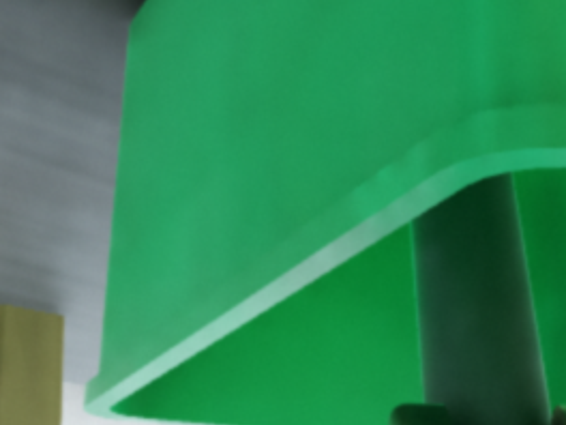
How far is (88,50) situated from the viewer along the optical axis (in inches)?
10.61

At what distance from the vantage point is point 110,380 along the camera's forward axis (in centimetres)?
21.5

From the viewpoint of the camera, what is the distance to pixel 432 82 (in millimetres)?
129

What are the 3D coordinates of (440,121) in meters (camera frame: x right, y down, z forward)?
(0.014, -0.008, 0.126)

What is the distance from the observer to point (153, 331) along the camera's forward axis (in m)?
0.203

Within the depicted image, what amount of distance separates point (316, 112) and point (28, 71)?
0.136m

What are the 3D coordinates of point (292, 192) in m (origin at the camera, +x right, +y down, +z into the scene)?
(0.001, -0.002, 0.159)

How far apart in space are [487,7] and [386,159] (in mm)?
19

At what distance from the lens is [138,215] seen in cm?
22.3

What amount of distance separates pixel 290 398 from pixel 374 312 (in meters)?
0.025

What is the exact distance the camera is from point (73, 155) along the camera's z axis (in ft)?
1.061

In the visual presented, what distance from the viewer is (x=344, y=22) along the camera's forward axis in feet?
0.501

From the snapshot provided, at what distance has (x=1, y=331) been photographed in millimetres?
451

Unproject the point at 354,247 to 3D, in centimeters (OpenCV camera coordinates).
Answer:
(0.7, 0.4, 14.2)

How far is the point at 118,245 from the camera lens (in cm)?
23.1
